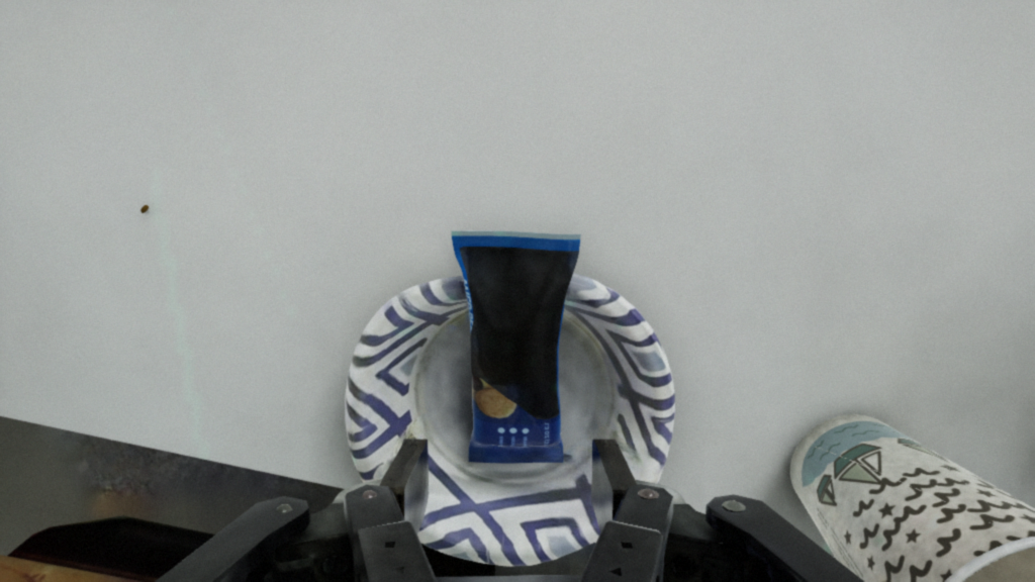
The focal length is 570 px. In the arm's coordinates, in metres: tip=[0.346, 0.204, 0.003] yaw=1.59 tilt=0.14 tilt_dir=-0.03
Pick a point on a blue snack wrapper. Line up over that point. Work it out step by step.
Blue snack wrapper: at (502, 346)
Where the gripper would land: (514, 381)
Offset right in the picture ~ -0.005 m
Offset up in the picture ~ 0.019 m
Picture right, in the arm's axes = (cos(yaw), sin(yaw)) = (cos(1.59), sin(1.59)) = (-0.019, 1.000)
Picture up, in the arm's axes = (-sin(yaw), cos(yaw)) = (-1.000, -0.019)
Move = offset right * picture right + offset up * picture up = -0.005 * (-0.019, 1.000) + 0.019 * (-1.000, -0.019) = (-0.019, -0.005) m
Target = tip + move = (0.346, 0.204) + (-0.019, -0.005) = (0.327, 0.199) m
Length of the move = sqrt((-0.019)**2 + (-0.005)**2) = 0.01965 m
Already lined up (within 0.02 m)? 0.01965 < 0.02, so yes
